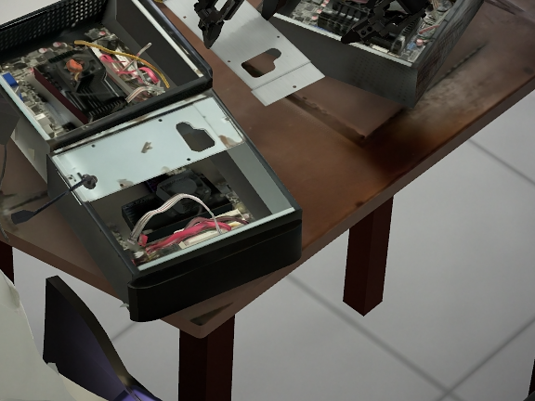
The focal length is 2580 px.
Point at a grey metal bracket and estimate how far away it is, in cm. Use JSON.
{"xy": [248, 40], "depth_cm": 263.3}
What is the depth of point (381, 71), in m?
2.804
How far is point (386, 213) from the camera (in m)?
3.536
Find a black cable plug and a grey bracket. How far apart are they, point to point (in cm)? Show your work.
Black cable plug: at (29, 214), depth ≈ 246.7 cm
Grey bracket: at (154, 144), depth ≈ 269.0 cm
Gap in the image plane ≈ 13.7 cm
Depth gap = 269.0 - 246.7 = 22.3 cm
Total distance = √(gap in the image plane² + depth gap²) = √(13.7² + 22.3²) = 26.2 cm
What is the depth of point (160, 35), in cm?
282.0
